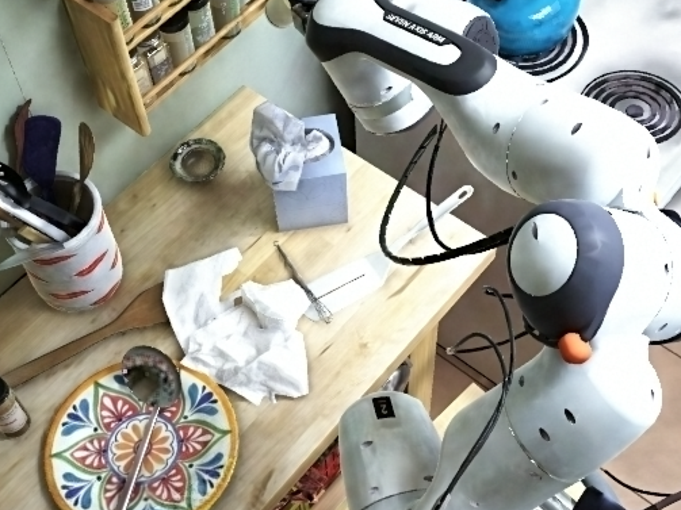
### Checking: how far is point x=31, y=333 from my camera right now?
about 5 feet

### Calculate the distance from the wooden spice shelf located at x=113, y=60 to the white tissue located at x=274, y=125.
about 1 foot

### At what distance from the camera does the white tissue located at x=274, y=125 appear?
about 5 feet

